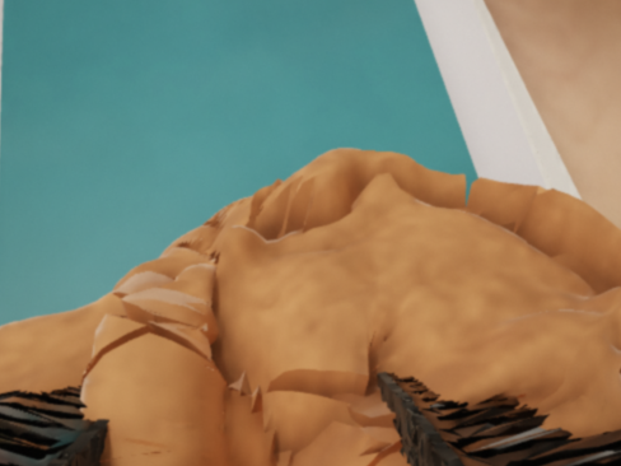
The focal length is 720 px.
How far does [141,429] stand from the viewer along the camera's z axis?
0.214 ft

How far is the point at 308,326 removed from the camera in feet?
0.298

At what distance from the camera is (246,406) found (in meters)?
0.087

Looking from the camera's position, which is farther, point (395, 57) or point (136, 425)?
point (395, 57)

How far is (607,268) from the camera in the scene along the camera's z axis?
0.106 m

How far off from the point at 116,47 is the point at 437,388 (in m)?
0.220

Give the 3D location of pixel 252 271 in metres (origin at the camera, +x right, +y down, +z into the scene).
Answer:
(-0.008, 0.005, 0.101)

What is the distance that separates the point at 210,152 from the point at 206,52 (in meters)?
0.045

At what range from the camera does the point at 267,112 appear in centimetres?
24.9

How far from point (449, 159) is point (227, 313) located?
6.21 inches

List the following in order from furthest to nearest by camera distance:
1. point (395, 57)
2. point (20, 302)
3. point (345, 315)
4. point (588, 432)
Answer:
point (395, 57) > point (20, 302) > point (345, 315) > point (588, 432)

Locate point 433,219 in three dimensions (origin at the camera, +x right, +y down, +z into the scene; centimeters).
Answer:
(1.9, -0.2, 10.9)

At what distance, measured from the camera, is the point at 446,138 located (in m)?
0.244

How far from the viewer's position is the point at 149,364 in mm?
72

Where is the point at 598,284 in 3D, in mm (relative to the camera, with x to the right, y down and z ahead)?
(42, 8, 106)

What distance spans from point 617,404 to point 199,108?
0.203m

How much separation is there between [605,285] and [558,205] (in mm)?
14

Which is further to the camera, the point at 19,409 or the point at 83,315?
the point at 83,315

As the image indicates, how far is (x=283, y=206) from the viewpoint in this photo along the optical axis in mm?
112

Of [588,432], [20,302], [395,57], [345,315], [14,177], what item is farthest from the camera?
[395,57]

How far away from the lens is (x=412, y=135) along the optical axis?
244mm

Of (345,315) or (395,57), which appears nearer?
(345,315)

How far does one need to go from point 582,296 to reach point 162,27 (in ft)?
0.689
